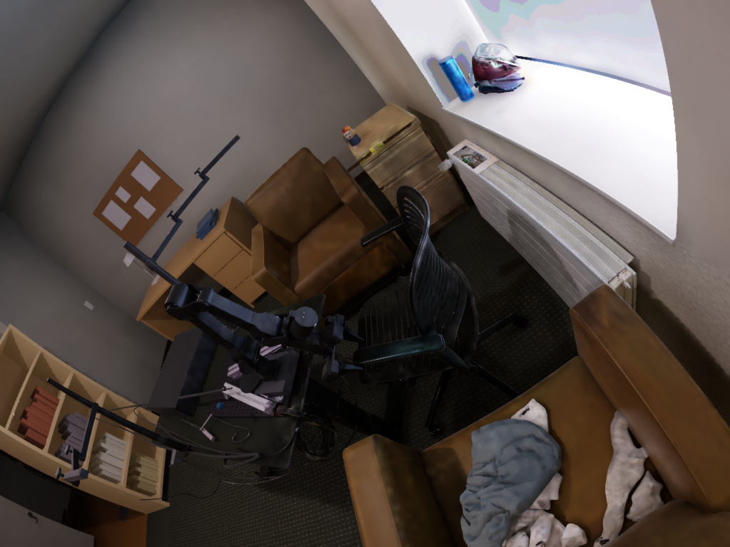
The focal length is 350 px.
Q: The flat white sock at (539, 414) is how far from the camera? (in centimeters)
A: 78 cm.
Q: The black office chair at (440, 285) is how far from the camera? (in centimeters)
A: 98 cm.
Q: The dark red peaked cap at (480, 67) is how far from the camera? (in centimeters)
A: 121 cm.
Q: The blue cylindrical container at (465, 93) is how far from the camera? (in centimeters)
A: 137 cm.
Q: The long white sock at (617, 497) is how far from the camera? (in centimeters)
A: 53 cm.
Q: The grey blue cloth at (487, 502) is how far from the camera? (in centimeters)
A: 62 cm.
